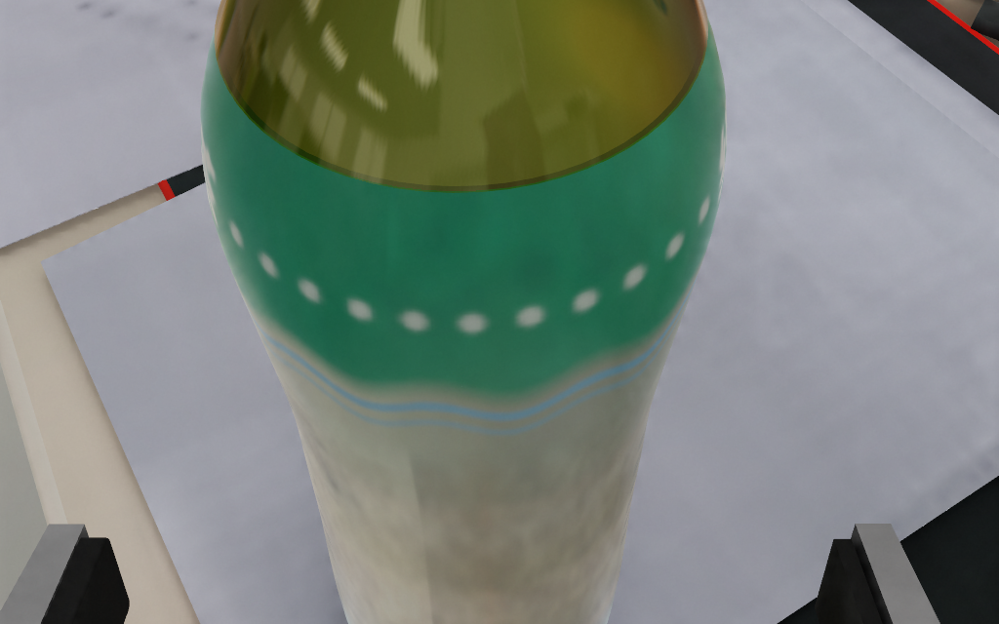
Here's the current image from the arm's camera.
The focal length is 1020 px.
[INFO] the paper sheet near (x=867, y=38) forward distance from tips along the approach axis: 272 mm
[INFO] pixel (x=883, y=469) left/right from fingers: Right 102 mm
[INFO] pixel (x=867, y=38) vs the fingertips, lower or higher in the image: Higher
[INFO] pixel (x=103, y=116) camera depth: 340 mm
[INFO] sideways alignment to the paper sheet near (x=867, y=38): Right 135 mm
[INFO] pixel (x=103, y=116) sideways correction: Left 129 mm
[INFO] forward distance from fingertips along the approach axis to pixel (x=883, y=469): 109 mm
